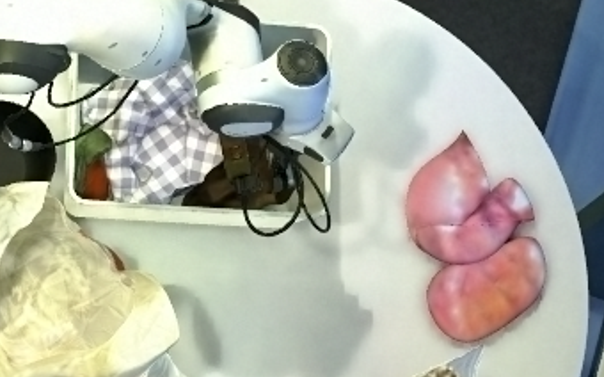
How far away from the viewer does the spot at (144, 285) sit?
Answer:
Roughly 320 centimeters.
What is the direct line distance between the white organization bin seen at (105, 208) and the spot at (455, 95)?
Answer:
About 62 centimeters apart.
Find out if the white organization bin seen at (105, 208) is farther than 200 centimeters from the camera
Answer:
Yep.
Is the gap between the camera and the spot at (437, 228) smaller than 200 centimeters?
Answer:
Nope.
